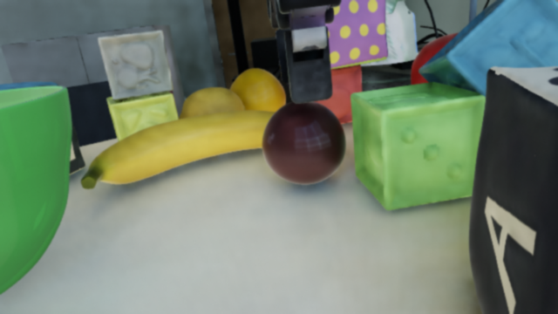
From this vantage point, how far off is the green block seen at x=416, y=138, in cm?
20.4 cm

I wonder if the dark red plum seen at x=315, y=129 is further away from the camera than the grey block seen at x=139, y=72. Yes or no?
No

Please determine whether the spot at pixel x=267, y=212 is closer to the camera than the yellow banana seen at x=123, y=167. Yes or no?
Yes

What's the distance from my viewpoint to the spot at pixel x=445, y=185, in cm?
21.5 cm

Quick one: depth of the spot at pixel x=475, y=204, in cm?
13.3 cm

